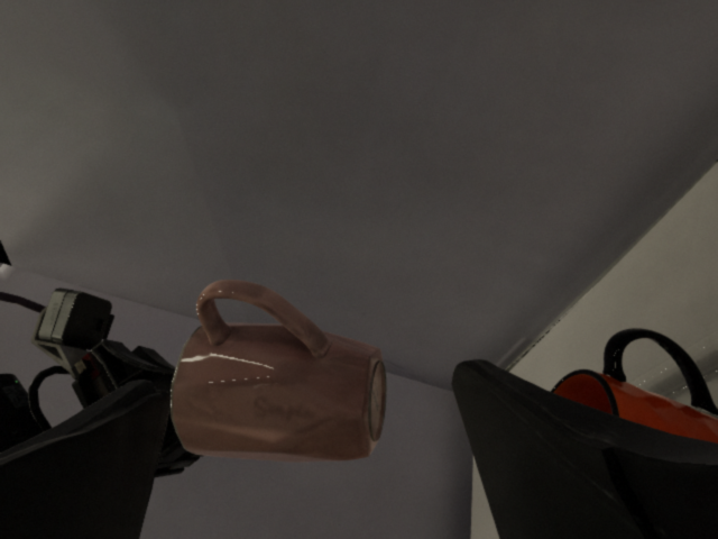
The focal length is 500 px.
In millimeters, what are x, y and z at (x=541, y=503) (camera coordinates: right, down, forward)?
(38, 48, 102)

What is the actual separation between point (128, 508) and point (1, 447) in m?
0.32

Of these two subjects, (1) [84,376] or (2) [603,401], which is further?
(1) [84,376]

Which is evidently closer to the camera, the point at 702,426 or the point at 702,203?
the point at 702,426

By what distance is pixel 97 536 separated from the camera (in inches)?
4.01

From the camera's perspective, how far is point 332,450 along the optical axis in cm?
27.8

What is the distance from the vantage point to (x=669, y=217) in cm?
55.3

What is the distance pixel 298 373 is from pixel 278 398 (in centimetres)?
1.7

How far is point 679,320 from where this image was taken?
487 mm

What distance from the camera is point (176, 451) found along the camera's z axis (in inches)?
13.10

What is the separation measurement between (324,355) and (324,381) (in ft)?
0.05

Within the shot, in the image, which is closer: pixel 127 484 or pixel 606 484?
pixel 606 484

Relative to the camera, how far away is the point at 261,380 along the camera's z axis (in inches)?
10.75

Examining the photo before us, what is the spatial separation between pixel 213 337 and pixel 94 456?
0.631ft

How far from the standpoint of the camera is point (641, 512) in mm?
75

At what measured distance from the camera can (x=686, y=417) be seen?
10.65 inches

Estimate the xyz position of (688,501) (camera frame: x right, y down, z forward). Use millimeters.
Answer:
(44, 31, 66)
